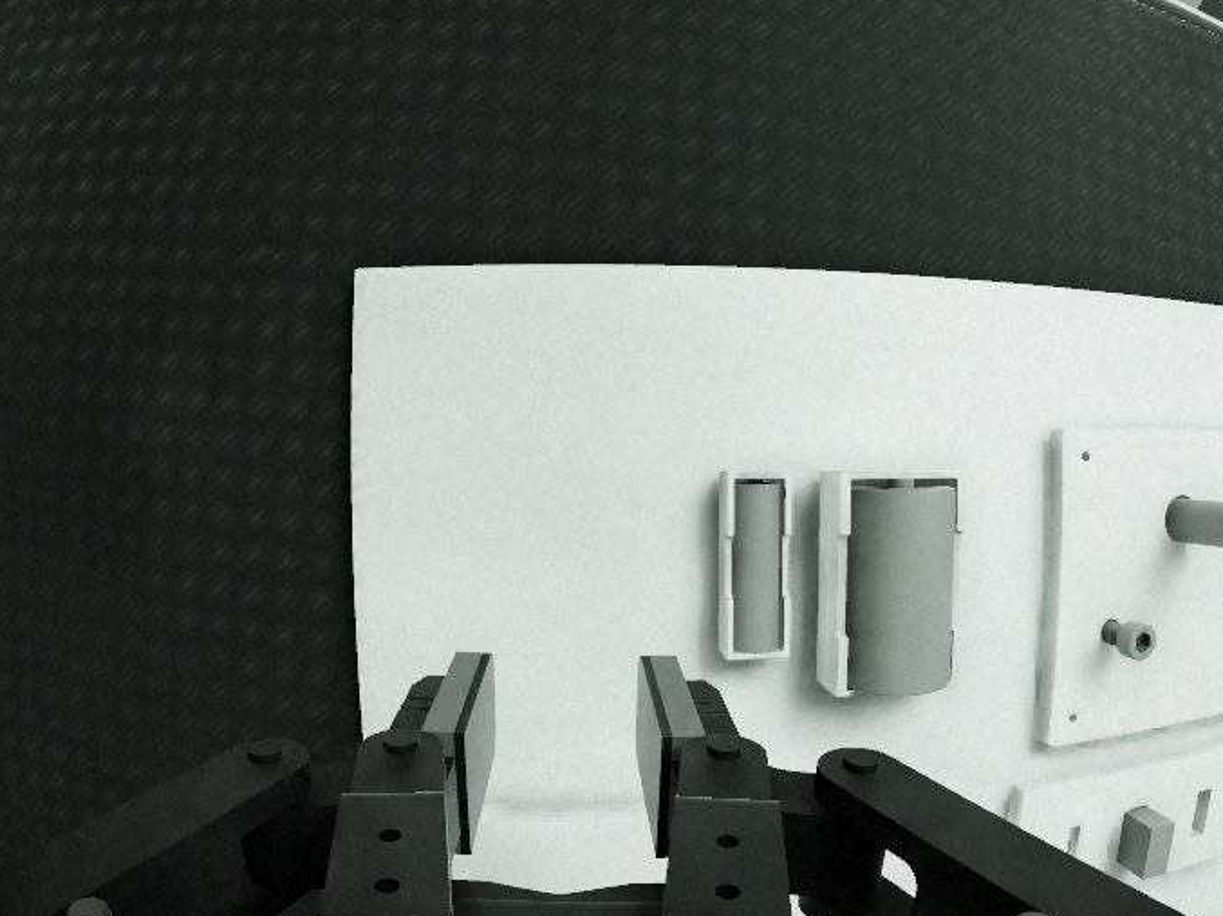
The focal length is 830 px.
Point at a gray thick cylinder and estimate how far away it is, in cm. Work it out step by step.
Location: (911, 528)
Opposite edges: (896, 695), (902, 478)
Apparent size = √((902 - 896)² + (695 - 478)²) = 217 px
True size ≈ 6.2 cm
Depth = focal length · true size / apparent size = 830 · 6.2 / 217 = 23.7 cm
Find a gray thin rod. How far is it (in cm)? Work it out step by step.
Location: (756, 560)
Opposite edges: (755, 478), (755, 654)
Apparent size = 654 - 478 = 176 px
True size ≈ 5.1 cm
Depth = focal length · true size / apparent size = 830 · 5.1 / 176 = 24.1 cm
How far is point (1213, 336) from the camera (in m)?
0.262
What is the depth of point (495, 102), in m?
0.249
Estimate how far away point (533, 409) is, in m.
0.244
